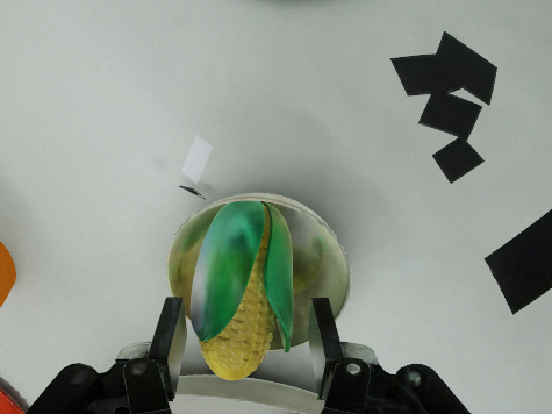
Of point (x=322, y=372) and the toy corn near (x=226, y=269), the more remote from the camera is the toy corn near (x=226, y=269).
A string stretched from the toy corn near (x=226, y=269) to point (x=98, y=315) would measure 14.6 centimetres.
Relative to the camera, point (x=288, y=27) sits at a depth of 15.9 centimetres.
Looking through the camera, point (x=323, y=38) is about 15.9 centimetres away.
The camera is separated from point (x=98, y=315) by 23.9 centimetres.
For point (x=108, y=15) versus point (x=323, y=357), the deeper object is point (x=108, y=15).
